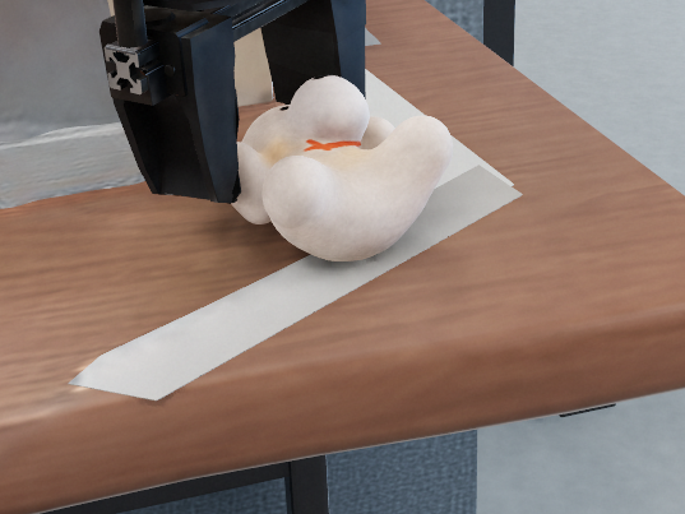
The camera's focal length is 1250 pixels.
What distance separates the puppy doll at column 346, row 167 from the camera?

~30.9 cm.

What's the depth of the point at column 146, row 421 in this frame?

~27.0 cm.

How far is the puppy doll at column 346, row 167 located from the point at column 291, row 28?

~5.6 cm.

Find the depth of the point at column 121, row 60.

~28.1 cm.

